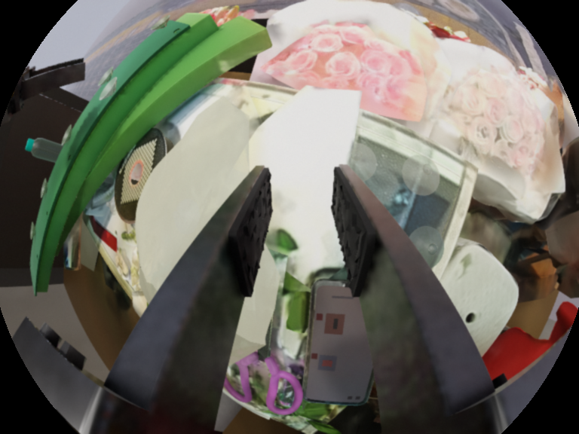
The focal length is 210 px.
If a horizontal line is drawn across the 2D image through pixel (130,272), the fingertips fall above it.
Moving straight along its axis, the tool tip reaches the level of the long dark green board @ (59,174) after 11 centimetres.
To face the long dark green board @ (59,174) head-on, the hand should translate 43 centimetres left and 0 centimetres up.
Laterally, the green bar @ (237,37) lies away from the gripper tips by 9 centimetres left.
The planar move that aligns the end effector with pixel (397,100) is 17 centimetres right and 7 centimetres up.
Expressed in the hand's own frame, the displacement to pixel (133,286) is 28 centimetres left, 21 centimetres down and 8 centimetres forward.
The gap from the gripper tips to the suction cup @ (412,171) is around 14 centimetres.
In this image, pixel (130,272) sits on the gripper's left.
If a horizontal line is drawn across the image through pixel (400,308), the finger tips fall above it.
